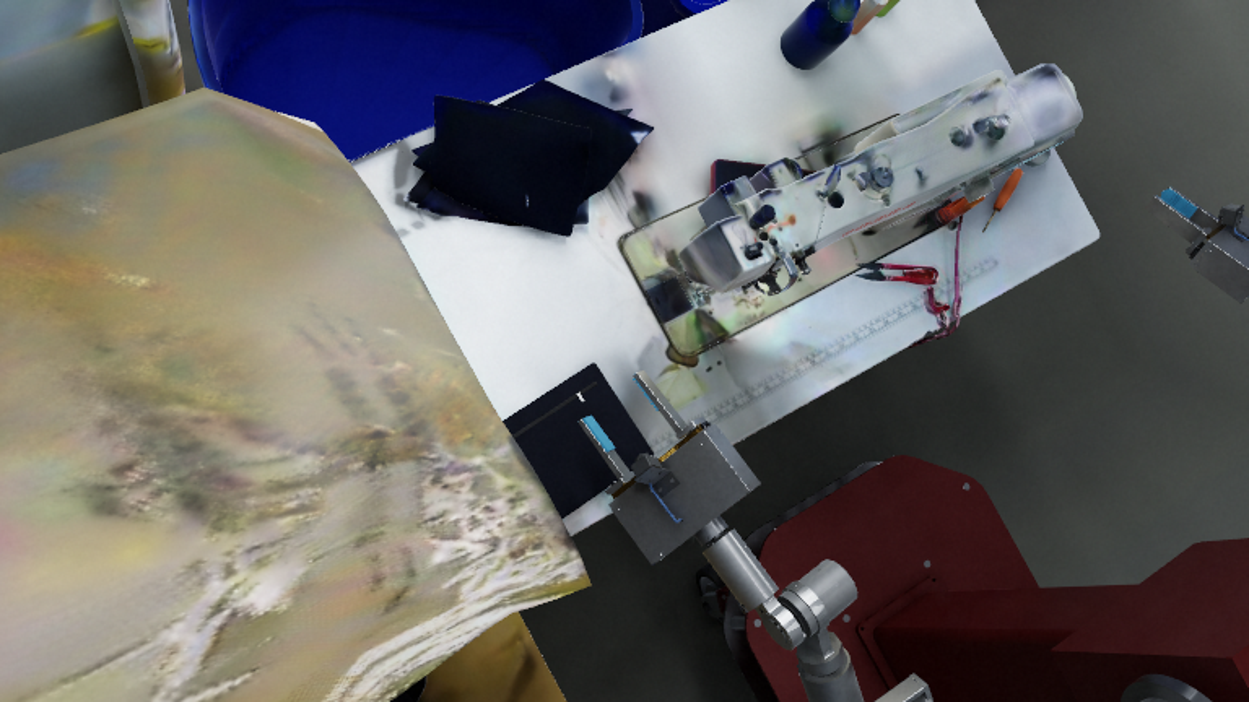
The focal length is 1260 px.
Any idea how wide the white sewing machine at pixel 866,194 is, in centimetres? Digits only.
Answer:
17
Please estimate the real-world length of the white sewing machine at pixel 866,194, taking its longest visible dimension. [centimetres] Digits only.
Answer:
56
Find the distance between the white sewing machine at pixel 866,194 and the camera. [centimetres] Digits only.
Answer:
147
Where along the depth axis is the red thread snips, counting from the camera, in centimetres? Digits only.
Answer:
172
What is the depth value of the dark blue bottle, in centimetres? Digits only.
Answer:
168
